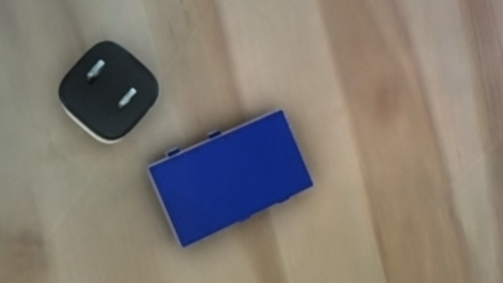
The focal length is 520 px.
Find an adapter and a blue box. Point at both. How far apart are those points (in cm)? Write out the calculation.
Adapter: at (104, 107), depth ≈ 17.1 cm
Blue box: at (219, 189), depth ≈ 19.8 cm
Gap across the image ≈ 5.0 cm
Depth gap = 19.8 - 17.1 = 2.7 cm
Total distance = √(gap across the image² + depth gap²) = √(5.0² + 2.7²) = 5.7 cm
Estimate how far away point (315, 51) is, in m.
0.224
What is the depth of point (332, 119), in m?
0.224
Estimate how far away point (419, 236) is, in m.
0.230
